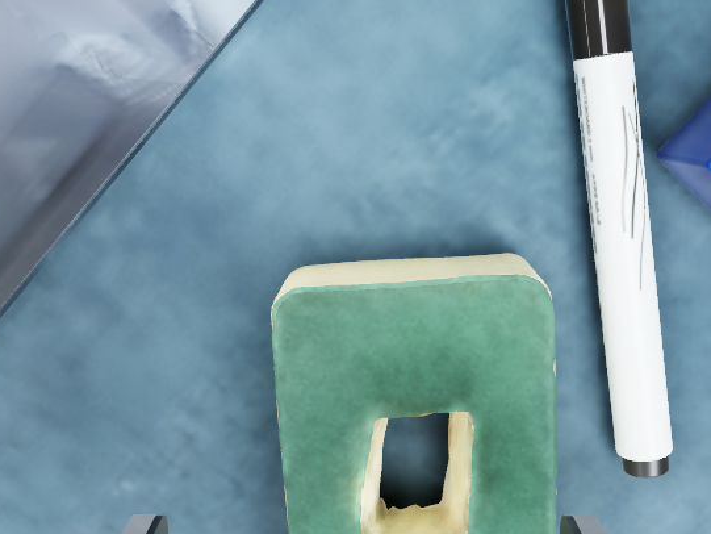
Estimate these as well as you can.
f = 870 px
the spot at pixel (107, 478) z distance from camera (cm): 26.0
more distant: the spot at pixel (305, 418) or the spot at pixel (44, 386): spot at pixel (44, 386)
the spot at pixel (373, 270) range from camera (cm): 23.2
